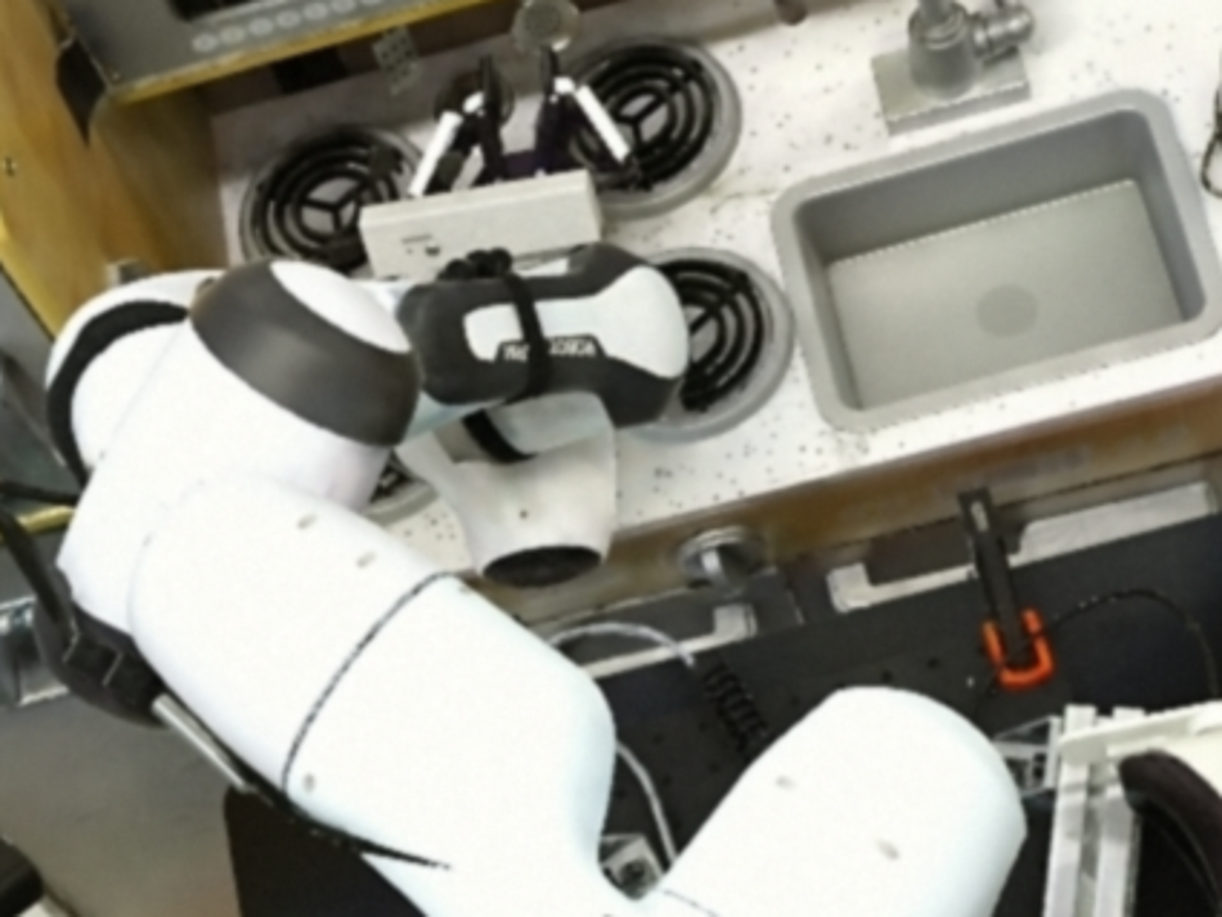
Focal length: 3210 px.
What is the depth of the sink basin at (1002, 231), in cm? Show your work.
True size ≈ 25.5 cm
Edges: (793, 320), (1201, 204)
Size in the image = √((1201 - 793)² + (320 - 204)²) = 424 px
Depth = focal length × true size / size in the image = 3210 × 25.5 / 424 = 193.1 cm
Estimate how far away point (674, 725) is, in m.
1.71
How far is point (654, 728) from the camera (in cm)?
171.2
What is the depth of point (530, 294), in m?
1.60
